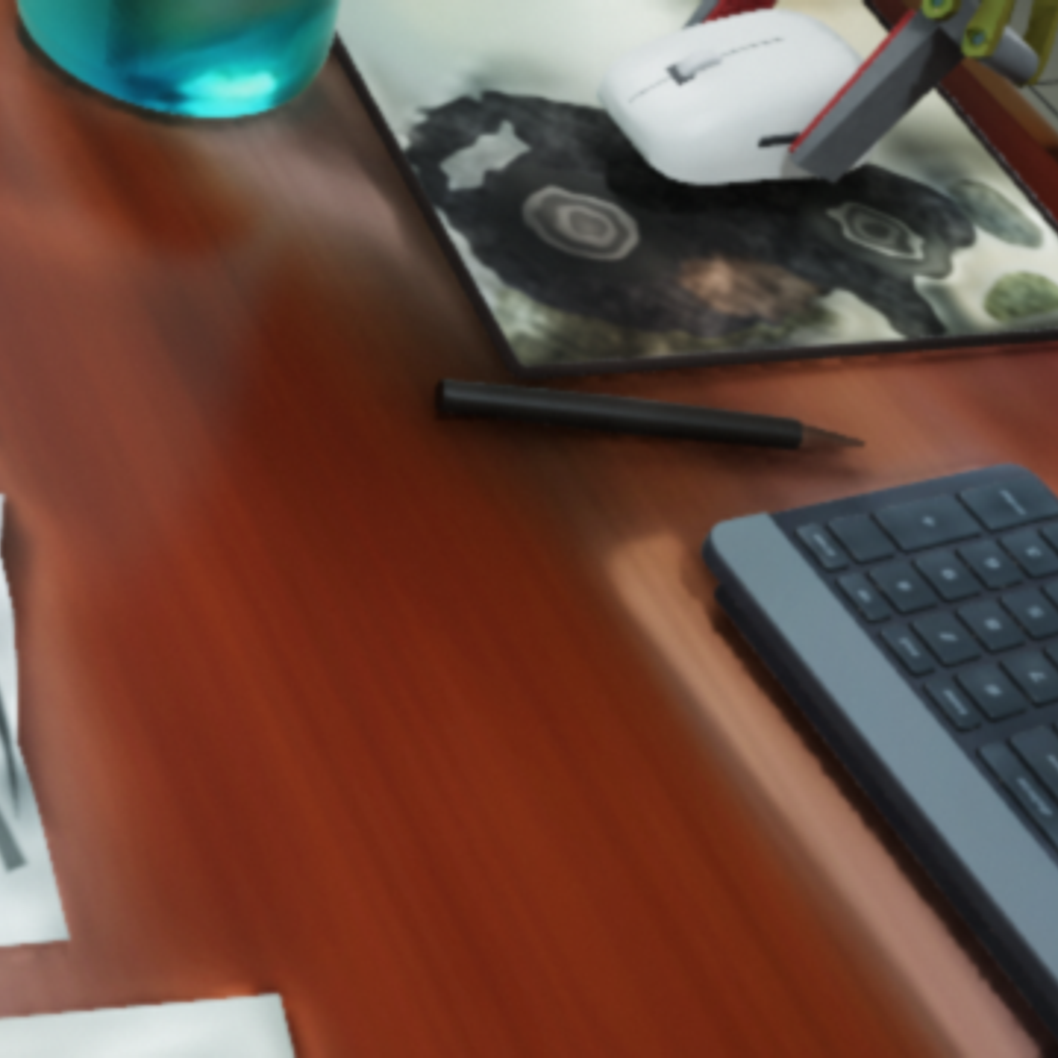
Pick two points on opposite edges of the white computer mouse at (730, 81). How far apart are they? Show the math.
Real size ~ 5.5 cm
Edges: (726, 17), (737, 182)
Size in pixels = sqrt((737 - 726)**2 + (182 - 17)**2) = 165 px
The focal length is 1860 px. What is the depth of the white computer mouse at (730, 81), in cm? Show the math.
Depth = focal length * real size / size in pixels = 1860 * 5.5 / 165 = 62.0 cm
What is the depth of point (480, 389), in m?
0.52
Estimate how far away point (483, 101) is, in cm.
63.5
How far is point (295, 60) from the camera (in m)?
0.59
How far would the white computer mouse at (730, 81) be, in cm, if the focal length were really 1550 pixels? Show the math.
Depth = focal length * real size / size in pixels = 1550 * 5.5 / 165 = 51.7 cm
